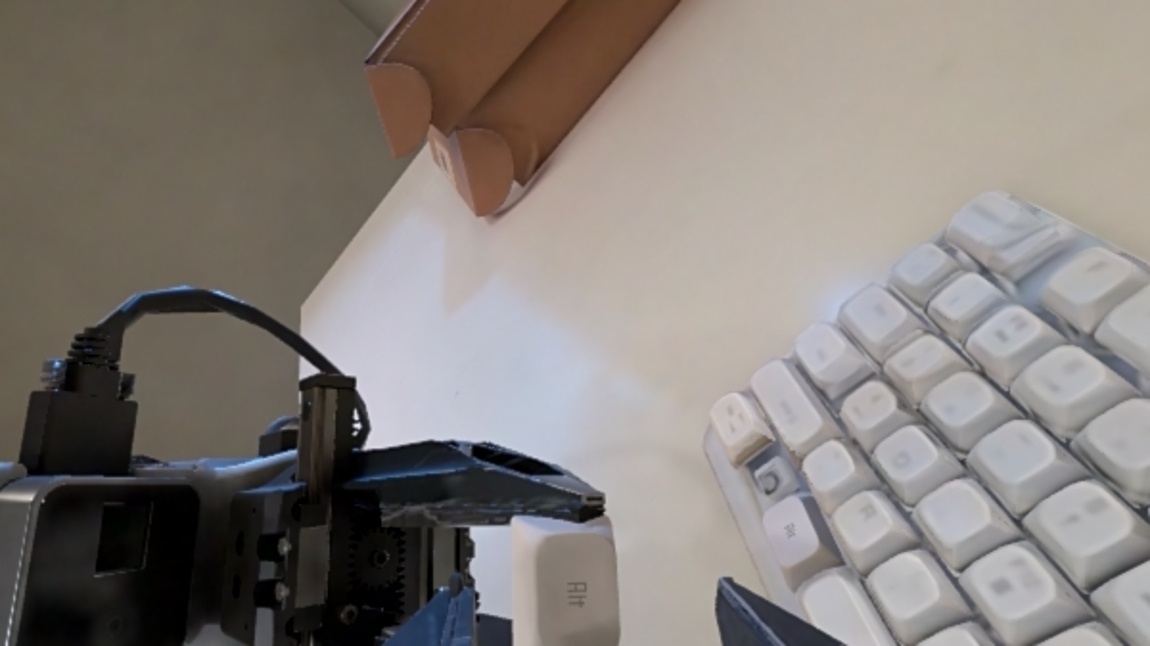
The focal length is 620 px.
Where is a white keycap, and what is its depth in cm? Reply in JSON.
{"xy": [558, 604], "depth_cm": 10.0}
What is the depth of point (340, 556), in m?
0.16
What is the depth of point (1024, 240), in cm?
17.5
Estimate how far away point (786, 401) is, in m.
0.20
